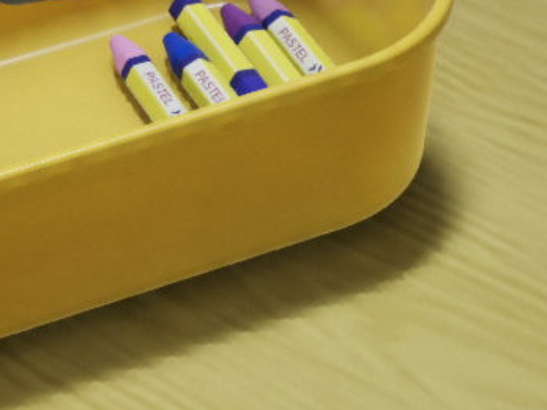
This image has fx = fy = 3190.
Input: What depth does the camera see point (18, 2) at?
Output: ~0.638 m.
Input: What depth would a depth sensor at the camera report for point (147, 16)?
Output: ~1.027 m.
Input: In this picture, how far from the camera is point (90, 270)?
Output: ~0.891 m.
